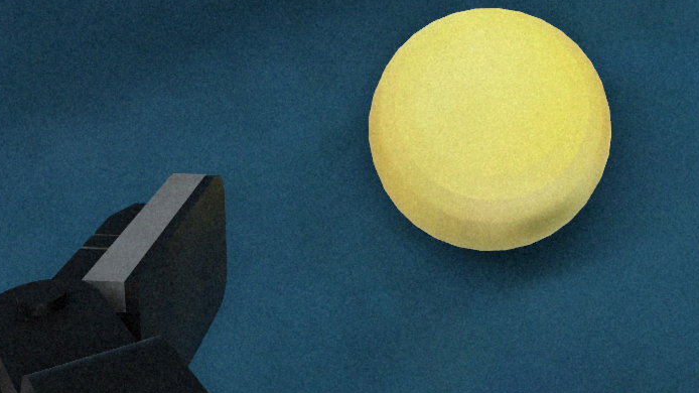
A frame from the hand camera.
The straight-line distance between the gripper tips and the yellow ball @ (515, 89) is 36 millimetres.
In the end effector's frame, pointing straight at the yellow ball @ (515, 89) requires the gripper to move up.
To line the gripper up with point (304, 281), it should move 41 millimetres left and 39 millimetres down.
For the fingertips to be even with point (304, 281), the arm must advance 55 millimetres.
